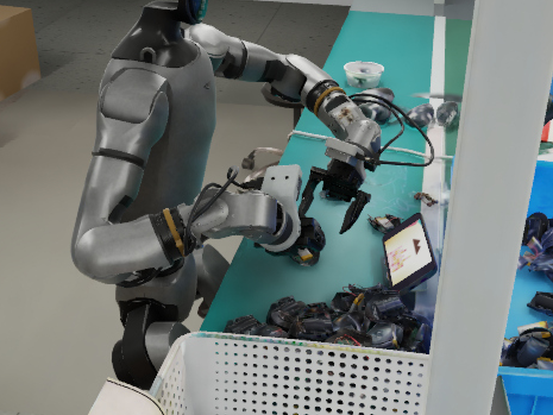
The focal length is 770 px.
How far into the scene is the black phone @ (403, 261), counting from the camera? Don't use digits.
one hundred nineteen centimetres
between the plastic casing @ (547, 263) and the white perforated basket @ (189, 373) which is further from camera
the plastic casing
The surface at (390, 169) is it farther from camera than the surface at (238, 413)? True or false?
true
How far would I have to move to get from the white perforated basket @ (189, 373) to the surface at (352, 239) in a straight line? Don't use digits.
fifty-one centimetres
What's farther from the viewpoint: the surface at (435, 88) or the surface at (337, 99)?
the surface at (435, 88)
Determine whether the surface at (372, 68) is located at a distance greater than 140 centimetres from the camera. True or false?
true
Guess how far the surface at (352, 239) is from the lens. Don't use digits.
one hundred thirty-three centimetres
